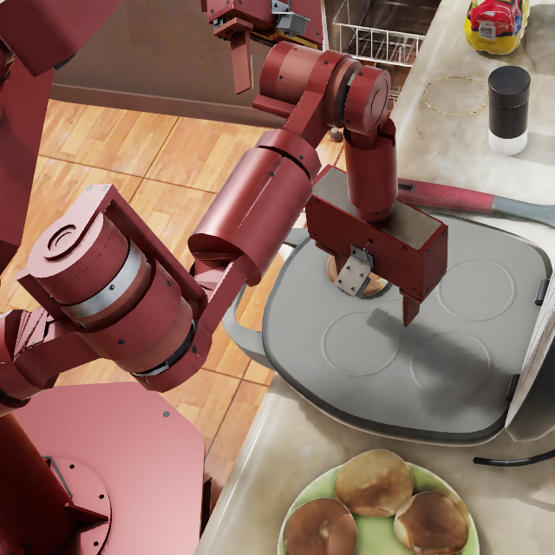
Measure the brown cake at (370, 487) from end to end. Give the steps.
Actual size: about 7.5 cm
Edge pixels: (350, 510), (399, 457)
Size in the image = sqrt((399 - 350)^2 + (510 - 457)^2) = 72 px
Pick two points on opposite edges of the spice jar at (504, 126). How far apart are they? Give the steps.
Actual size: about 4.6 cm
Edge pixels: (489, 126), (527, 126)
Size in the image = 527 - 489 = 38 px
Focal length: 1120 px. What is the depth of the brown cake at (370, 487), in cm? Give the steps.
Distance from the camera = focal length * actual size / size in the image = 1120 * 7.5 / 72 = 116.7 cm
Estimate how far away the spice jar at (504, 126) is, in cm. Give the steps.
Distance from the camera = focal length * actual size / size in the image = 1120 * 4.6 / 38 = 135.6 cm
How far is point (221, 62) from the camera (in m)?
2.625
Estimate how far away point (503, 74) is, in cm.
134.1
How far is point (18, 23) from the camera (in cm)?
96.4
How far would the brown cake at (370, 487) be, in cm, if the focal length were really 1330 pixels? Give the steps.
Distance from the camera = focal length * actual size / size in the image = 1330 * 7.5 / 72 = 138.5 cm
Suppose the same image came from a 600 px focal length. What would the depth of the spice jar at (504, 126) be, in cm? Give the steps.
Distance from the camera = focal length * actual size / size in the image = 600 * 4.6 / 38 = 72.6 cm
